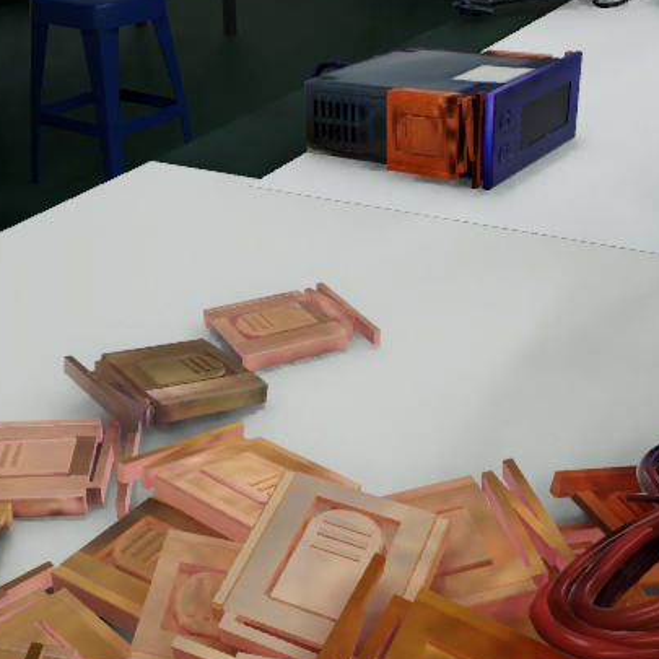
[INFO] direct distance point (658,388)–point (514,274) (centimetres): 7.0
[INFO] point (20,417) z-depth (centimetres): 22.9
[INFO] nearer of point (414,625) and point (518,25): point (414,625)
